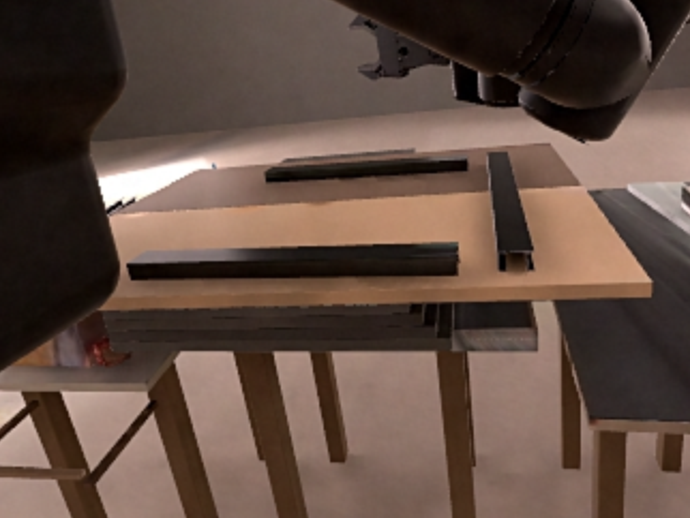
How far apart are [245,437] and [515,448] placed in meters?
0.874

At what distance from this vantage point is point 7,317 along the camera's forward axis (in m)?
0.331

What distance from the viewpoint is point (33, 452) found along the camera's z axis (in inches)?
74.98

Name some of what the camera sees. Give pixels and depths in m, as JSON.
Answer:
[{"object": "black profile", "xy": [506, 238], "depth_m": 0.527}, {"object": "brown sheet", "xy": [536, 159], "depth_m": 0.869}, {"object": "dark grey tabletop", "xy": [633, 362], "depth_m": 0.638}]

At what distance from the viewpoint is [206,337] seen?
729 mm

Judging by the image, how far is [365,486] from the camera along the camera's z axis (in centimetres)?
151.1

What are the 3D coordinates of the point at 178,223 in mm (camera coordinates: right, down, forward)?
(-256, -76, 825)

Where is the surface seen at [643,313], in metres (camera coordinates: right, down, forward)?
(0.470, 0.070, 0.724)

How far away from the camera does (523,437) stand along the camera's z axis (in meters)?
1.549

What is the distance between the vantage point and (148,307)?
0.600 meters

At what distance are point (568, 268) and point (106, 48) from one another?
0.456 meters

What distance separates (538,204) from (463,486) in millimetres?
658

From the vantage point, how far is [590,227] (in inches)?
22.47

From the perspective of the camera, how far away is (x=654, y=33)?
0.913 ft
